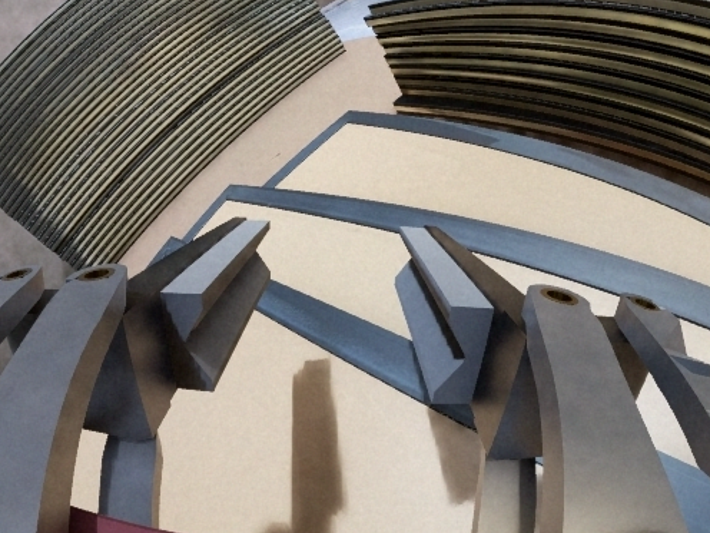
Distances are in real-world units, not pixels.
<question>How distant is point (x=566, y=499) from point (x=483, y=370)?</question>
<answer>0.05 m</answer>
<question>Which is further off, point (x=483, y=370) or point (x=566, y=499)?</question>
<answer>point (x=483, y=370)</answer>
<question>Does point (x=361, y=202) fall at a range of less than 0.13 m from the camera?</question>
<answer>nope</answer>
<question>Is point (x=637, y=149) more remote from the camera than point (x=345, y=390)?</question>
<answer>yep</answer>
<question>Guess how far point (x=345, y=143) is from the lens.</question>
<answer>0.32 m</answer>
